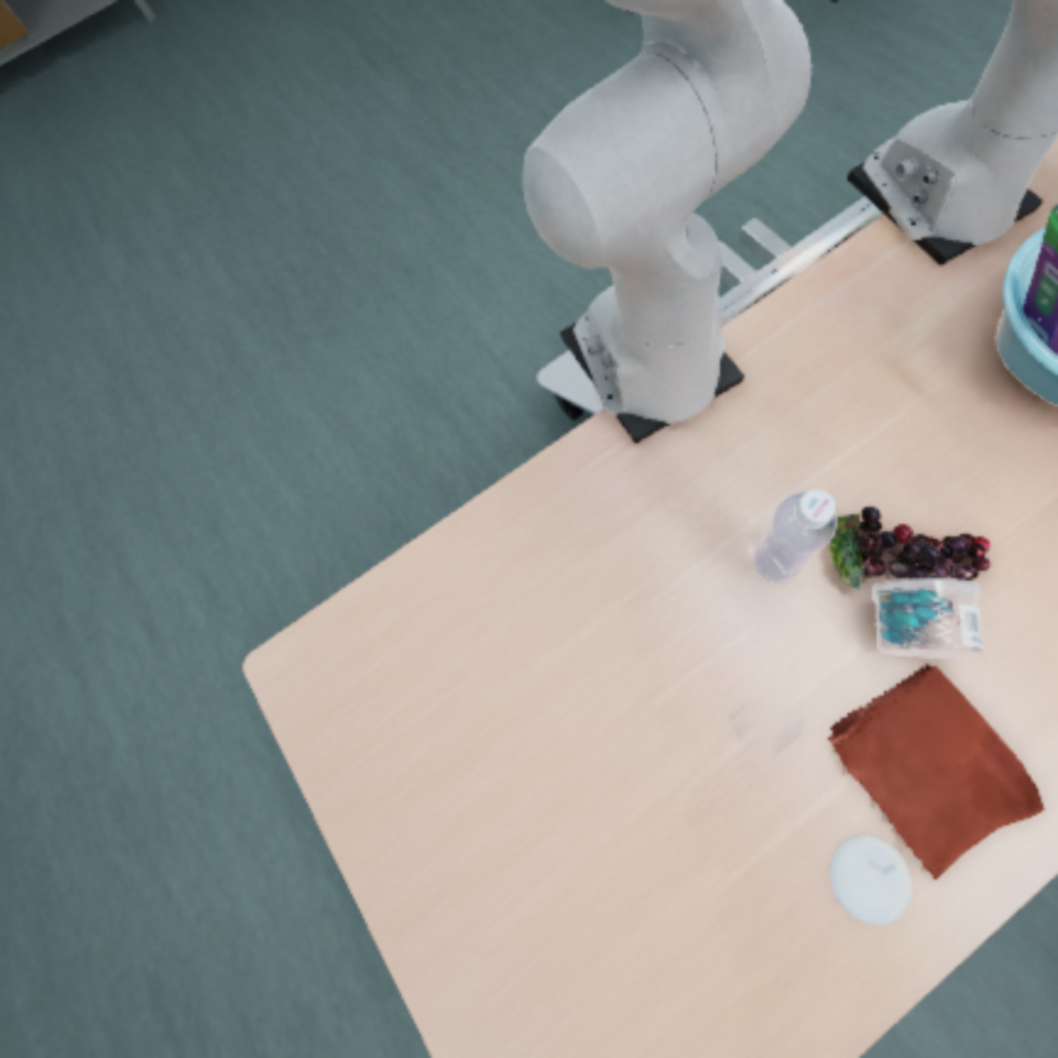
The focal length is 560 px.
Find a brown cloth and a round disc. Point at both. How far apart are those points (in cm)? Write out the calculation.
Brown cloth: at (973, 777), depth ≈ 57.8 cm
Round disc: at (885, 882), depth ≈ 56.0 cm
Offset across the image ≈ 13.9 cm
Depth offset = 57.8 − 56.0 = 1.8 cm
Total distance = √(offset across the image² + depth offset²) = √(13.9² + 1.8²) = 14.0 cm
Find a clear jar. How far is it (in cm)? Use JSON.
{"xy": [912, 625], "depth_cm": 55.7}
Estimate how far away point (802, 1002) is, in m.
0.538
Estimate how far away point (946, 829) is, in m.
0.565
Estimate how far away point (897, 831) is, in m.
0.569
